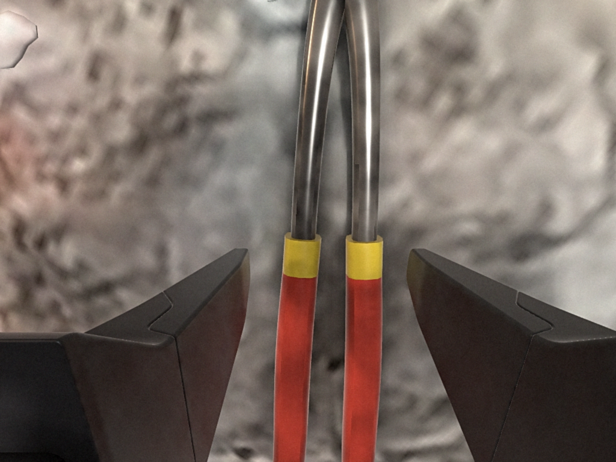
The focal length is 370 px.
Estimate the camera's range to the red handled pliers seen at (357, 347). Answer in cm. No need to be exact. 12 cm
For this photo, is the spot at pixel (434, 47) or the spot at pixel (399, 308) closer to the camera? The spot at pixel (434, 47)
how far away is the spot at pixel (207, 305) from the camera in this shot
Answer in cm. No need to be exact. 7 cm
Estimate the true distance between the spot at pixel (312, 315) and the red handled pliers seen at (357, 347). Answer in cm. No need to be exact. 2 cm
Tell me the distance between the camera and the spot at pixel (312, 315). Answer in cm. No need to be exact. 12 cm
